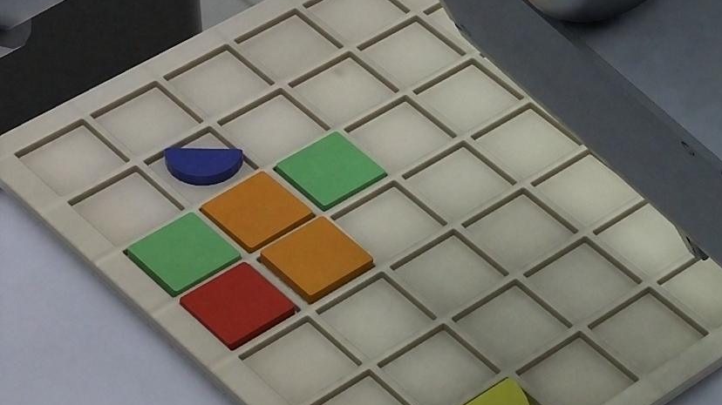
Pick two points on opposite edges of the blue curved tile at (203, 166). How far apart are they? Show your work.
Physical size: about 2.4 cm
Opposite edges: (166, 166), (241, 166)
Size in the image = 241 - 166 = 75 px
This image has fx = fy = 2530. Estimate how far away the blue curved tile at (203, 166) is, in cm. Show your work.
Depth = focal length * physical size / size in the image = 2530 * 2.4 / 75 = 81.0 cm
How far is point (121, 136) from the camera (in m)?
0.830
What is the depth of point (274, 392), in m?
0.753
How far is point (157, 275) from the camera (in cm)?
78.2
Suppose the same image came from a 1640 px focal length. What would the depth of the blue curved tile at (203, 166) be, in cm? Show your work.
Depth = focal length * physical size / size in the image = 1640 * 2.4 / 75 = 52.5 cm
